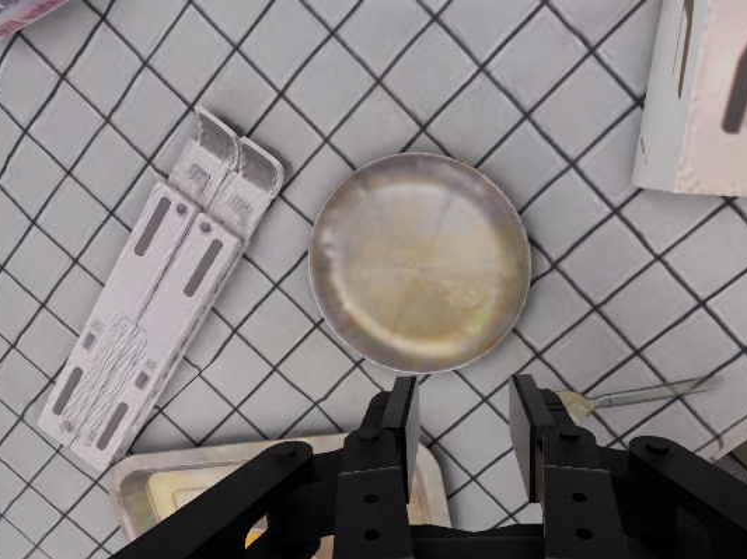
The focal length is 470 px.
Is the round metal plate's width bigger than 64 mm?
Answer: Yep.
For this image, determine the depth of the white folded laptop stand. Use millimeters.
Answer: From where the picture was taken, the white folded laptop stand is about 339 mm away.
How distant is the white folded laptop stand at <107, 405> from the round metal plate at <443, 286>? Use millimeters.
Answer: The direct distance between the round metal plate at <443, 286> and the white folded laptop stand at <107, 405> works out to 258 mm.
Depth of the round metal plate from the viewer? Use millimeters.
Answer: From the lens, the round metal plate is about 303 mm away.
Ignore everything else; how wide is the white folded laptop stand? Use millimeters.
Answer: The estimated width of the white folded laptop stand is 66 mm.
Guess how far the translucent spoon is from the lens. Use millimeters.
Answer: Relative to the camera, the translucent spoon sits at a depth of 298 mm.
